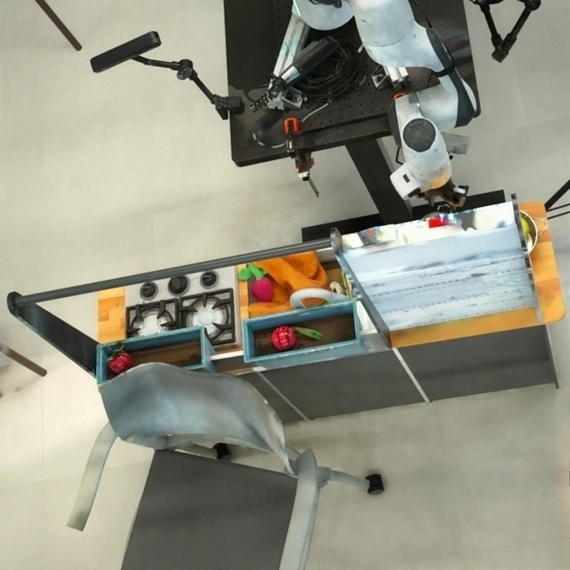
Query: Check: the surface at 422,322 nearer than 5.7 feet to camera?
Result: No
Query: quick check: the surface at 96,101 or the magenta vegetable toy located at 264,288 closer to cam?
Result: The magenta vegetable toy located at 264,288
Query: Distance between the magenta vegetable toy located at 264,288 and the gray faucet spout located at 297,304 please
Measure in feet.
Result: About 0.8 feet
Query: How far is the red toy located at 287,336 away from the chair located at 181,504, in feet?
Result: About 1.8 feet
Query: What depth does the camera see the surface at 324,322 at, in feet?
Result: About 7.8 feet
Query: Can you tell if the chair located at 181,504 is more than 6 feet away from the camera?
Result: Yes
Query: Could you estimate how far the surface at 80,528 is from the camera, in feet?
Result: About 8.0 feet
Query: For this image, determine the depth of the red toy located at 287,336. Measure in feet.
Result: About 7.8 feet
